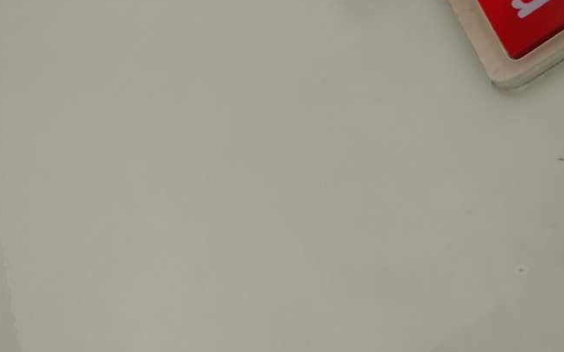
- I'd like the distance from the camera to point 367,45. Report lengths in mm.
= 589
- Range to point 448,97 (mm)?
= 563
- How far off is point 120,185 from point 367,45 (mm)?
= 117
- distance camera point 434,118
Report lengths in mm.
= 564
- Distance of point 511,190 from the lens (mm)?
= 539
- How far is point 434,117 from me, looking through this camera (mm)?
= 564
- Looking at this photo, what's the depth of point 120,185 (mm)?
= 630
